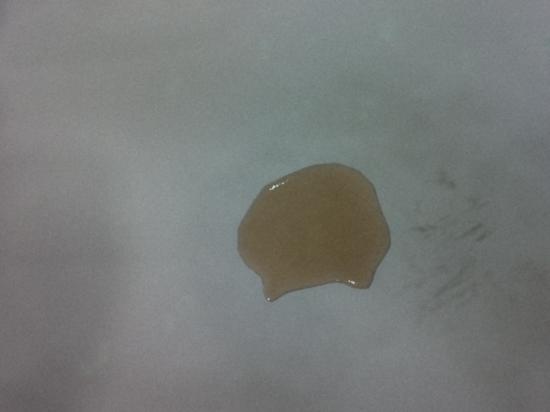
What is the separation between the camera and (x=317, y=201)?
0.411m

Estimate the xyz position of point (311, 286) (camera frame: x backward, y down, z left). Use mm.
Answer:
(-388, 35, -16)

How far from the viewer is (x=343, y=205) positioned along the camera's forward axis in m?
0.407

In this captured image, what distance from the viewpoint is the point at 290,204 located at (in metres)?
0.413

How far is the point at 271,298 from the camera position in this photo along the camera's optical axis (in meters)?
0.388

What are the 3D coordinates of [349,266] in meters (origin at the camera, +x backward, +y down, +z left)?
(-0.388, 0.027, -0.033)

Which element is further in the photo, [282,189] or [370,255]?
[282,189]

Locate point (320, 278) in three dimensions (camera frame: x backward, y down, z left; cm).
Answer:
(-38.8, 3.2, -2.0)

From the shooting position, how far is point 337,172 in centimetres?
41.8

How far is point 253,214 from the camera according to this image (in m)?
0.415

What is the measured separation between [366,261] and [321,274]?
0.020m

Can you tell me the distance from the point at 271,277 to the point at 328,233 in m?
0.033

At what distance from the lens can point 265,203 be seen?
1.367ft

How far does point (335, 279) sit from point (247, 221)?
5.4 cm

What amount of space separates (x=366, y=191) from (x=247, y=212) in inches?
2.25

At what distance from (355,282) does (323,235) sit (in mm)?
29

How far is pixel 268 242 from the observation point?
0.404 metres

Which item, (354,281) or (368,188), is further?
(368,188)

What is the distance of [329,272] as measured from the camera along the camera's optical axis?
388 millimetres

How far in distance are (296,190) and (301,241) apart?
0.094 feet

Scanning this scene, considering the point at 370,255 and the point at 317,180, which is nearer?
the point at 370,255
